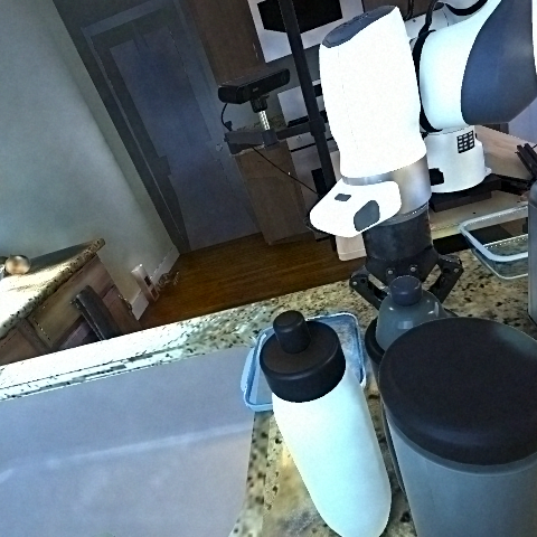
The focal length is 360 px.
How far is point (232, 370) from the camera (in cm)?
72.1
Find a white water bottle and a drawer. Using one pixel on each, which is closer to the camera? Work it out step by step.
White water bottle: pixel (357, 469), depth ≈ 26.5 cm
Drawer: pixel (53, 314), depth ≈ 132.7 cm
Comparison: 26.5 < 132.7
Answer: white water bottle
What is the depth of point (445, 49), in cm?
33.8
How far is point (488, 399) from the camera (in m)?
0.142
